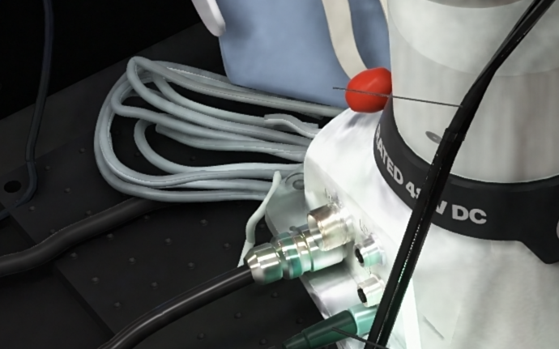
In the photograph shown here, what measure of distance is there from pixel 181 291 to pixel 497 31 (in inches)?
13.28

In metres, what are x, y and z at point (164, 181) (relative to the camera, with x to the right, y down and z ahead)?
(-0.069, 0.004, 1.174)

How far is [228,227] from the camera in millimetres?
1173

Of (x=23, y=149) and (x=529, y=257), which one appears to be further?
(x=23, y=149)

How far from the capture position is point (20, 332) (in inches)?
44.99

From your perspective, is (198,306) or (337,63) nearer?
(198,306)

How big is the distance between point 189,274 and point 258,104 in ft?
0.41

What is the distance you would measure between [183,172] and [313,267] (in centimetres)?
15.4

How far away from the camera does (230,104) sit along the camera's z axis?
1.25 metres

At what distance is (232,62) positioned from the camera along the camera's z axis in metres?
1.23

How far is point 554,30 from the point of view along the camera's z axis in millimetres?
869

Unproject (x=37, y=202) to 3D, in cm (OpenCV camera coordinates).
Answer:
(-14.8, 1.7, 120.2)

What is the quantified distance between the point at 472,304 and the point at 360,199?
0.08 metres

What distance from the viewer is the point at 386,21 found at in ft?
3.79

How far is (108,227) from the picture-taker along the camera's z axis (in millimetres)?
1174

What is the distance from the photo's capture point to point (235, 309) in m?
1.12

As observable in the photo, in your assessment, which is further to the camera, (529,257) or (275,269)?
(275,269)
